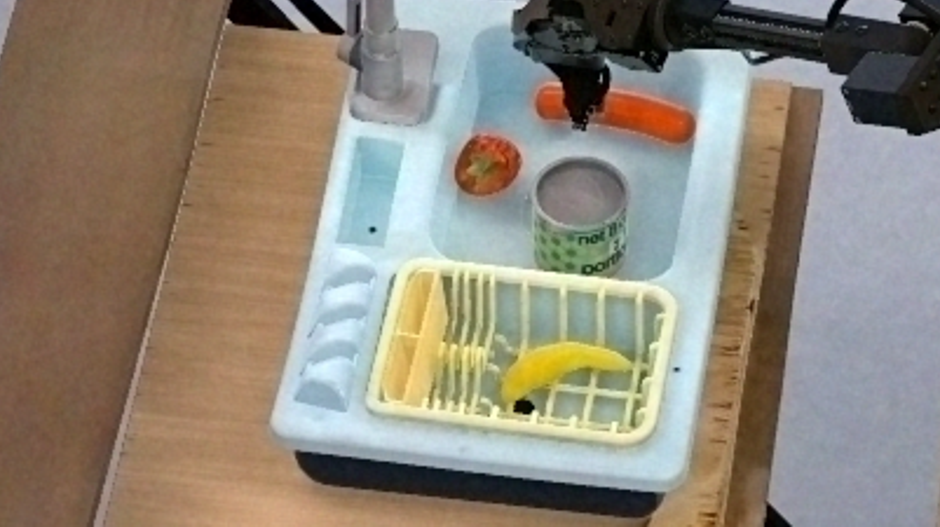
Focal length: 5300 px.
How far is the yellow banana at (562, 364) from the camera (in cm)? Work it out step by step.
Real size ≈ 6.9 cm
Edge pixels: (504, 381), (609, 351)
Size in the image = sqrt((609 - 504)^2 + (381 - 351)^2) = 109 px
Distance from the camera = focal length * real size / size in the image = 5300 * 6.9 / 109 = 335.5 cm
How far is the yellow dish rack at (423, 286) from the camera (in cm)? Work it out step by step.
Real size ≈ 18.2 cm
Edge pixels: (379, 334), (667, 370)
Size in the image = sqrt((667 - 379)^2 + (370 - 334)^2) = 290 px
Distance from the camera = focal length * real size / size in the image = 5300 * 18.2 / 290 = 332.6 cm
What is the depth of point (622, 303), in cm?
336.7
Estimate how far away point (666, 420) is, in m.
3.287
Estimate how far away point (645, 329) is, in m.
3.380
